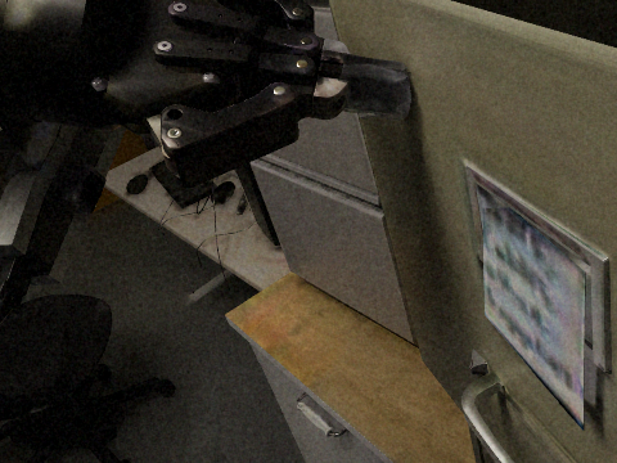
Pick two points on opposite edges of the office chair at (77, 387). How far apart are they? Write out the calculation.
Actual span ~ 55.7 cm
Edges: (77, 294), (77, 448)
Span in pixels = 448 - 294 = 154 px
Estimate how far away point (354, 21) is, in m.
0.324
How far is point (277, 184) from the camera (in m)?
1.164
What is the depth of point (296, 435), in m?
1.552
